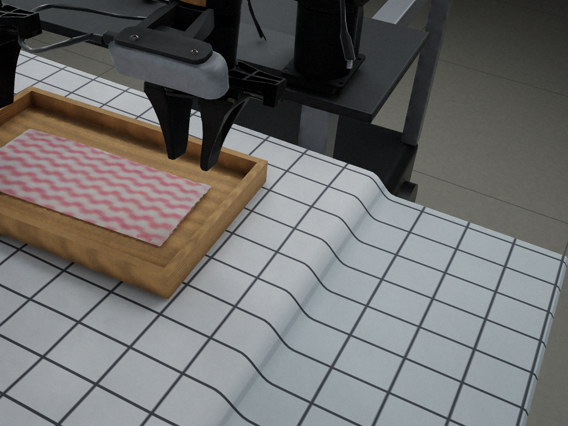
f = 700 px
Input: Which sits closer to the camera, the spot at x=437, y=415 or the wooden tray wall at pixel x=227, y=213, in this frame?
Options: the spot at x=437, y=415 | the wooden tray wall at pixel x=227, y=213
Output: the spot at x=437, y=415
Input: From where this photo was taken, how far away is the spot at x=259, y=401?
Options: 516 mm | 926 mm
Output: 516 mm
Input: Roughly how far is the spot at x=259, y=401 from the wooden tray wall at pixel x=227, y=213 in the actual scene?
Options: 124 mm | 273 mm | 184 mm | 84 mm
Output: 184 mm
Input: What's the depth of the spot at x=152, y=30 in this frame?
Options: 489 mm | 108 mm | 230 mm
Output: 489 mm
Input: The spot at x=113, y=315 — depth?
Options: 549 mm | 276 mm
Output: 549 mm
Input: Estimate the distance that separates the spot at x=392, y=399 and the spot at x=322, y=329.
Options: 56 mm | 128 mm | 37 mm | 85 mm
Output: 85 mm
